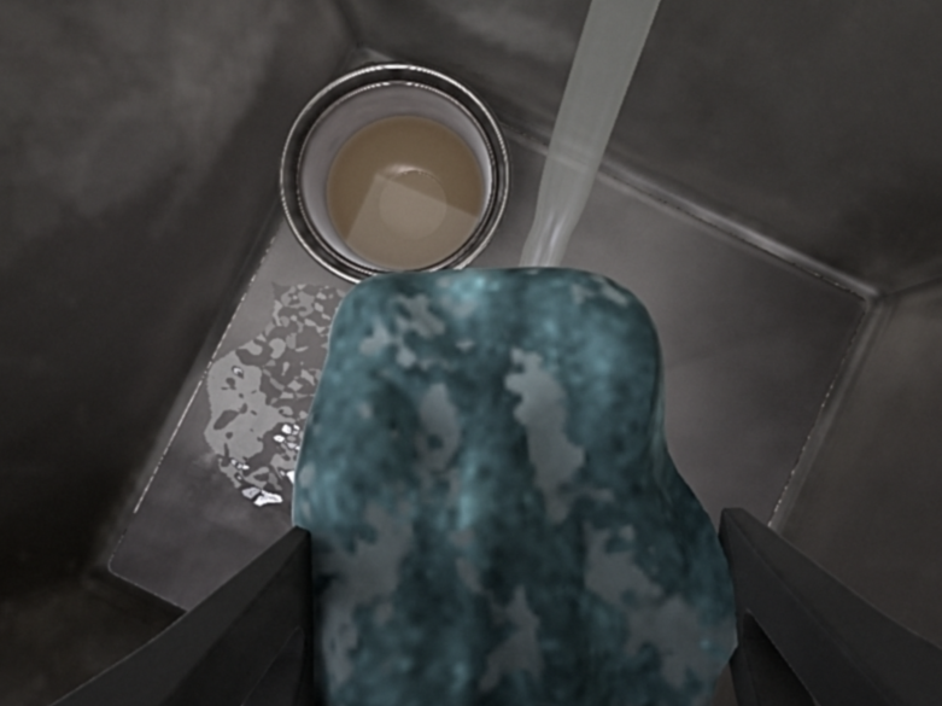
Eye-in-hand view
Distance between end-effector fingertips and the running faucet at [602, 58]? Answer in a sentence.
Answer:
The straight-line distance between the gripper tips and the running faucet at [602, 58] is 93 mm.
